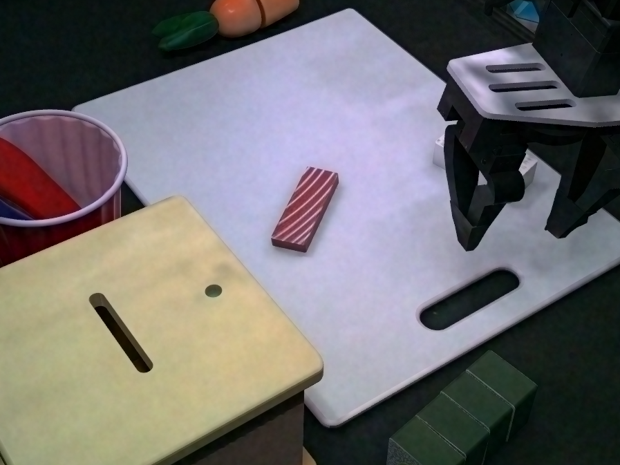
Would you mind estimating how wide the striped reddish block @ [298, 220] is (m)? roughly 0.03 metres
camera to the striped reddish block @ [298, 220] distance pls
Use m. Roughly 0.67 metres.
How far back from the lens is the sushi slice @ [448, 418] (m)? 0.54 metres or so.
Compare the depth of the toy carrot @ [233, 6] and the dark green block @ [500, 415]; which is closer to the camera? The dark green block, it seems.
